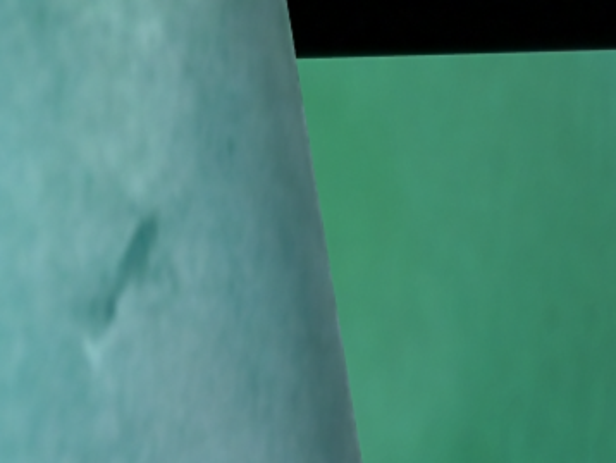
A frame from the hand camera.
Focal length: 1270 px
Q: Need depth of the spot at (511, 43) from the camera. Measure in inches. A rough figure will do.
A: Approximately 21 in
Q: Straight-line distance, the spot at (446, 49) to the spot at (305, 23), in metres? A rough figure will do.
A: Approximately 0.07 m
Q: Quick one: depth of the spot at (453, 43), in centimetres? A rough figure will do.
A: Approximately 56 cm
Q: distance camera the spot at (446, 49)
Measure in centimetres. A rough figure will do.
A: Approximately 56 cm
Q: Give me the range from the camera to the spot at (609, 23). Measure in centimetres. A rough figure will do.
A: Approximately 51 cm
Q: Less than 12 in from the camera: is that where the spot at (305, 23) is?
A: No
